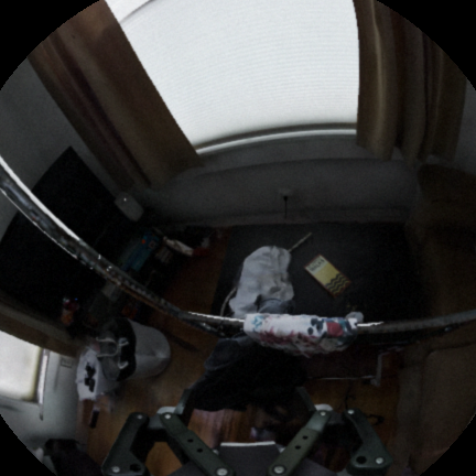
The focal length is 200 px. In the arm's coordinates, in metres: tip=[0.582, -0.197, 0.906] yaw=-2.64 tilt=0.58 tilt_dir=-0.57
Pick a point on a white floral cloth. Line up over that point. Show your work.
White floral cloth: pixel (324, 339)
Going straight down, the gripper lands at: (291, 370)
Error right in the image ≈ 0.095 m
Error up in the image ≈ 0.061 m
Image right, in the arm's axes = (cos(yaw), sin(yaw)) = (cos(-2.64), sin(-2.64)) = (-0.877, -0.481)
Image up, in the arm's axes = (-sin(yaw), cos(yaw)) = (0.481, -0.877)
Move = error right × image right + error up × image up = 0.095 × (-0.877, -0.481) + 0.061 × (0.481, -0.877) = (-0.054, -0.099) m
Goal = tip + move = (0.582, -0.197) + (-0.054, -0.099) = (0.528, -0.296) m
Distance to move = √((-0.054)² + (-0.099)²) = 0.113 m
Lined up before moving (within 0.02 m)? 0.113 ≥ 0.02, so no
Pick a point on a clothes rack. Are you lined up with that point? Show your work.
Clothes rack: pixel (63, 236)
Going straight down, the gripper lands at: (291, 370)
Error right in the image ≈ -0.190 m
Error up in the image ≈ 0.133 m
Image right, in the arm's axes = (cos(yaw), sin(yaw)) = (cos(-2.64), sin(-2.64)) = (-0.877, -0.481)
Image up, in the arm's axes = (-sin(yaw), cos(yaw)) = (0.481, -0.877)
Move = error right × image right + error up × image up = -0.190 × (-0.877, -0.481) + 0.133 × (0.481, -0.877) = (0.231, -0.025) m
Goal = tip + move = (0.582, -0.197) + (0.231, -0.025) = (0.813, -0.222) m
Distance to move = √(0.231² + (-0.025)²) = 0.232 m
Lined up (within 0.02 m)? 0.232 ≥ 0.02, so no
